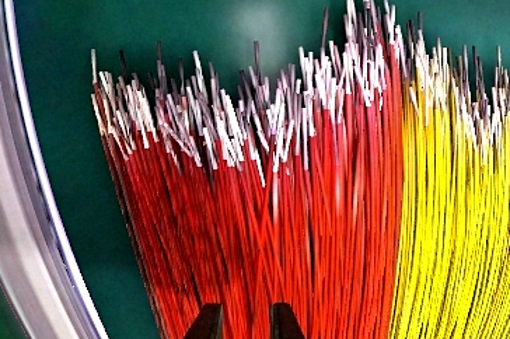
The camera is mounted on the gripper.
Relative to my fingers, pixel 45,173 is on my left.
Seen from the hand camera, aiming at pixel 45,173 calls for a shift up.
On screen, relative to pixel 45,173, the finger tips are lower.
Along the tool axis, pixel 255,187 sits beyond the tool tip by 2.6 centimeters.
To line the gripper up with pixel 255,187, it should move 0.1 centimeters to the right and 2.8 centimeters up.
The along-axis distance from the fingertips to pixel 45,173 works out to 4.0 centimeters.
